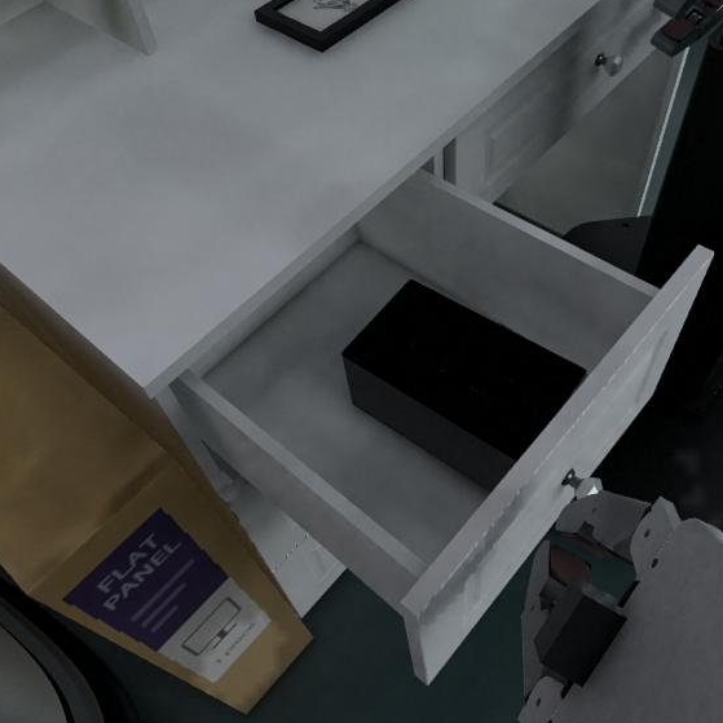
Is the brown cardboard box at pixel [98, 523] farther from the camera than pixel [714, 267]? Write 1 for yes and 0 for no. 0
Which is closer to the camera if you compare pixel [684, 417] and pixel [422, 173]? It looks like pixel [422, 173] is nearer.
Does the gap between the lens and pixel [470, 620] exceed 80 centimeters? Write 1 for yes and 0 for no. 0
depth of pixel [404, 340]
[centimetres] Close to 71.1 centimeters.
